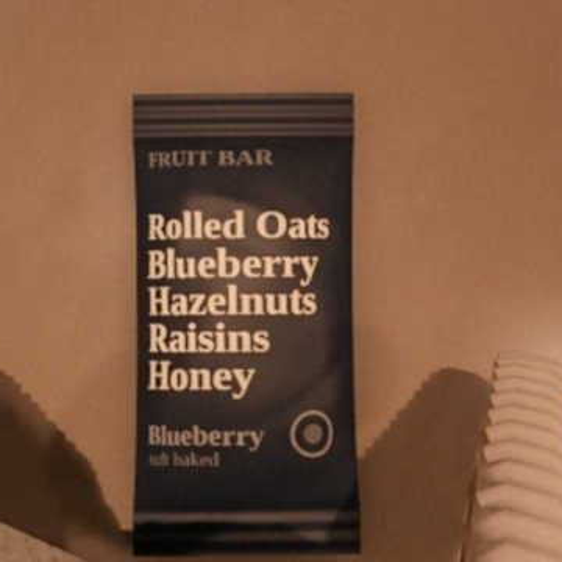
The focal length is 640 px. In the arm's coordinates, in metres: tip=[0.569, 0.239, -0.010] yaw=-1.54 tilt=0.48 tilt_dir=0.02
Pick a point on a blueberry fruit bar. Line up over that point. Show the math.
Blueberry fruit bar: at (248, 300)
Going straight down, the gripper lands at: (214, 378)
Offset right in the picture ≈ 0.010 m
Offset up in the picture ≈ 0.020 m
Picture right, in the arm's axes = (cos(yaw), sin(yaw)) = (cos(-1.54), sin(-1.54)) = (0.031, -1.000)
Picture up, in the arm's axes = (-sin(yaw), cos(yaw)) = (1.000, 0.031)
Move = offset right · picture right + offset up · picture up = 0.010 · (0.031, -1.000) + 0.020 · (1.000, 0.031) = (0.020, -0.009) m
New position = tip + move = (0.569, 0.239) + (0.020, -0.009) = (0.589, 0.230) m
Distance to move = √(0.020² + (-0.009)²) = 0.022 m
Lined up already (within 0.02 m)? 0.022 ≥ 0.02, so no
